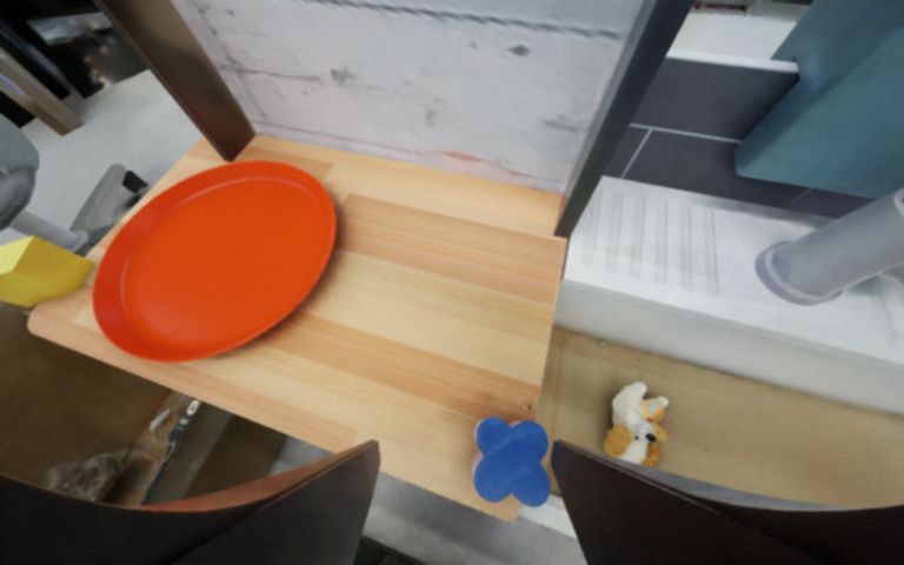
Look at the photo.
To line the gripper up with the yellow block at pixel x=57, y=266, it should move 0.31 m to the left and 0.03 m up.
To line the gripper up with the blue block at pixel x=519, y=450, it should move 0.03 m to the right and 0.03 m down.
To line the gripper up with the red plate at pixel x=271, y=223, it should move 0.16 m to the left and 0.05 m up.
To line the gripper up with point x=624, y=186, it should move 0.15 m to the right and 0.08 m up.
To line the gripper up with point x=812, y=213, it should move 0.30 m to the right and 0.06 m up.
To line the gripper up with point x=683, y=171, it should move 0.19 m to the right and 0.09 m up.
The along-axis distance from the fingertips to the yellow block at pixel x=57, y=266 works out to 0.14 m.
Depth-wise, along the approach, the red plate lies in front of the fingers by 0.18 m.
